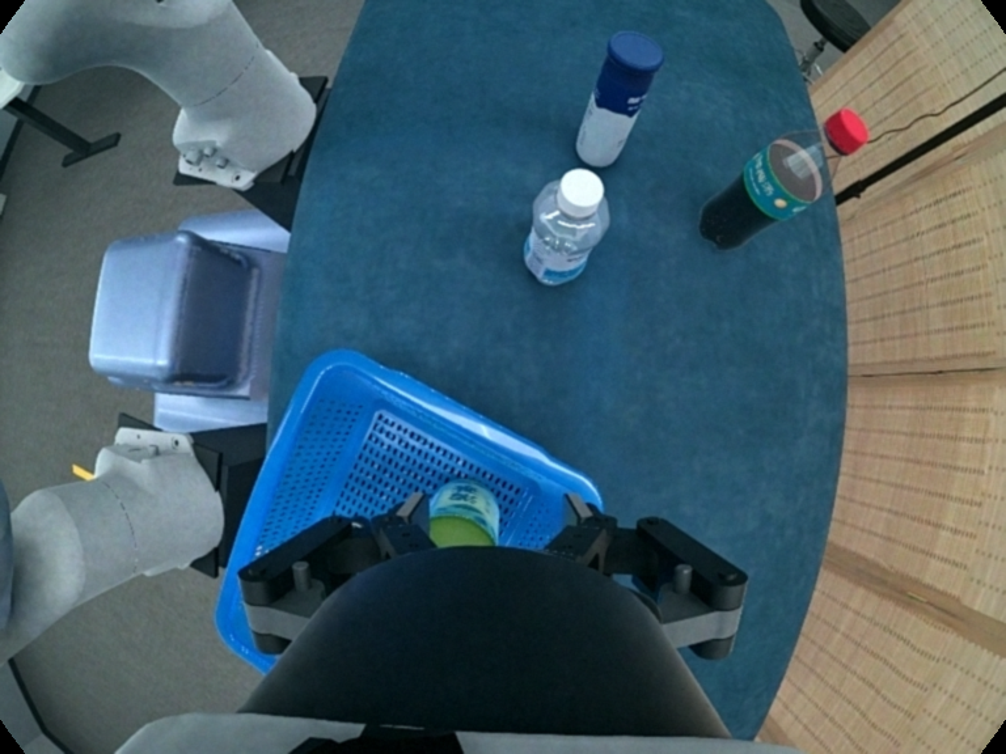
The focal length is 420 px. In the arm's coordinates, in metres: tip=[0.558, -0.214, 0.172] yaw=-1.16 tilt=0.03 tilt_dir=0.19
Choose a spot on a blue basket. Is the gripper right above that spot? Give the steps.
Blue basket: pixel (367, 386)
Going straight down, the gripper lands at: (497, 455)
Offset right in the image ≈ -0.119 m
Offset up in the image ≈ 0.060 m
Image right, in the arm's axes = (cos(yaw), sin(yaw)) = (cos(-1.16), sin(-1.16)) = (0.399, -0.917)
Image up, in the arm's axes = (-sin(yaw), cos(yaw)) = (0.917, 0.399)
Move = offset right * image right + offset up * image up = -0.119 * (0.399, -0.917) + 0.060 * (0.917, 0.399) = (0.008, 0.133) m
Target = tip + move = (0.558, -0.214) + (0.008, 0.133) = (0.566, -0.081) m
Length of the move = sqrt(0.008^2 + 0.133^2) = 0.133 m
Lined up (within 0.02 m)? 0.133 >= 0.02, so no
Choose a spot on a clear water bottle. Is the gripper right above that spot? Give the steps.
Clear water bottle: pixel (563, 244)
Going straight down, the gripper lands at: (497, 455)
Offset right in the image ≈ 0.048 m
Offset up in the image ≈ 0.166 m
Image right, in the arm's axes = (cos(yaw), sin(yaw)) = (cos(-1.16), sin(-1.16)) = (0.399, -0.917)
Image up, in the arm's axes = (-sin(yaw), cos(yaw)) = (0.917, 0.399)
Move = offset right * image right + offset up * image up = 0.048 * (0.399, -0.917) + 0.166 * (0.917, 0.399) = (0.171, 0.022) m
Target = tip + move = (0.558, -0.214) + (0.171, 0.022) = (0.729, -0.192) m
Length of the move = sqrt(0.171^2 + 0.022^2) = 0.172 m
Lined up (within 0.02 m)? 0.172 >= 0.02, so no
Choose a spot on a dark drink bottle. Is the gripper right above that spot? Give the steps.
Dark drink bottle: pixel (810, 172)
Going straight down, the gripper lands at: (497, 455)
Offset right in the image ≈ 0.240 m
Offset up in the image ≈ 0.224 m
Image right, in the arm's axes = (cos(yaw), sin(yaw)) = (cos(-1.16), sin(-1.16)) = (0.399, -0.917)
Image up, in the arm's axes = (-sin(yaw), cos(yaw)) = (0.917, 0.399)
Move = offset right * image right + offset up * image up = 0.240 * (0.399, -0.917) + 0.224 * (0.917, 0.399) = (0.301, -0.131) m
Target = tip + move = (0.558, -0.214) + (0.301, -0.131) = (0.859, -0.345) m
Length of the move = sqrt(0.301^2 + (-0.131)^2) = 0.328 m
Lined up (within 0.02 m)? 0.328 >= 0.02, so no
